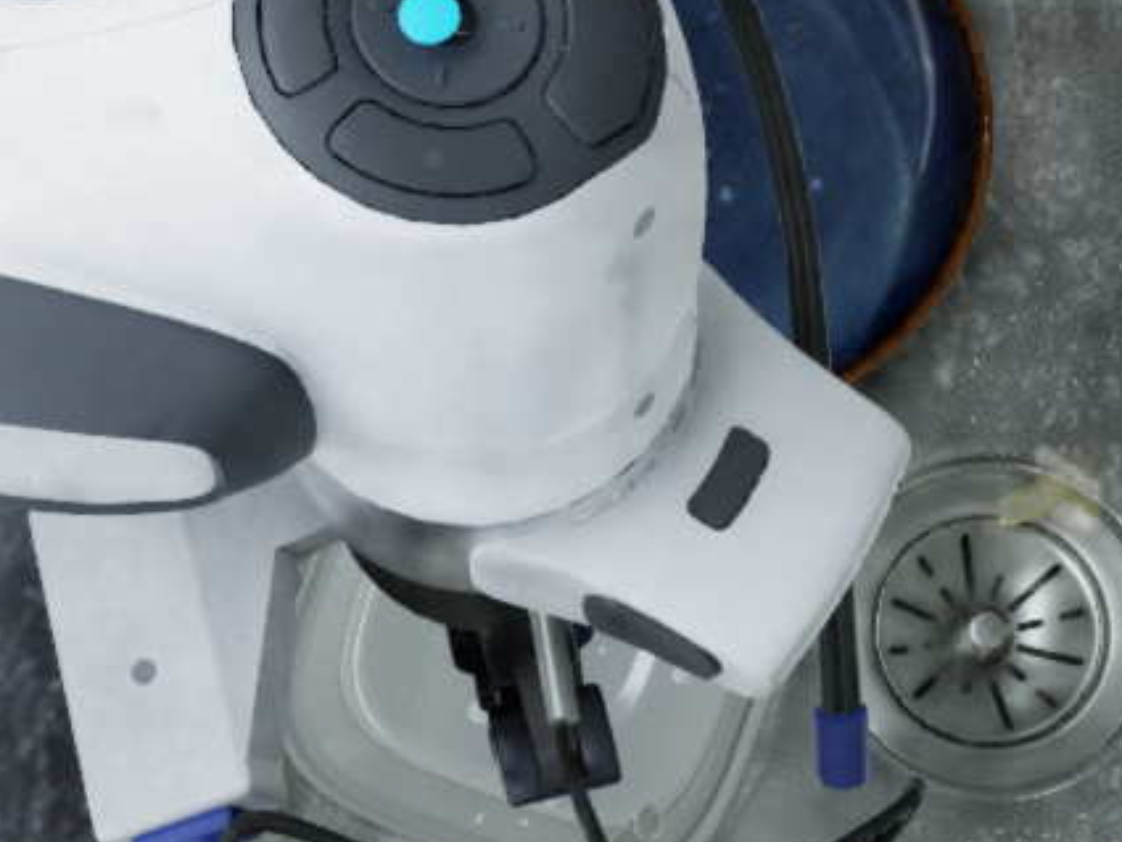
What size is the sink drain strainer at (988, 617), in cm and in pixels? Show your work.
Real size ~ 8.1 cm
Opposite edges: (988, 520), (988, 743)
Apparent size = 743 - 520 = 223 px
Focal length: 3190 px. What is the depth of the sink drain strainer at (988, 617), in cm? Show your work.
Distance = focal length * real size / apparent size = 3190 * 8.1 / 223 = 115.9 cm
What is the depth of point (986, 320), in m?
1.146
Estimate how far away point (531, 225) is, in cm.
51.2
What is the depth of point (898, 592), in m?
1.146
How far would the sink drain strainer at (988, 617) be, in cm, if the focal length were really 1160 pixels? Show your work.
Distance = focal length * real size / apparent size = 1160 * 8.1 / 223 = 42.1 cm
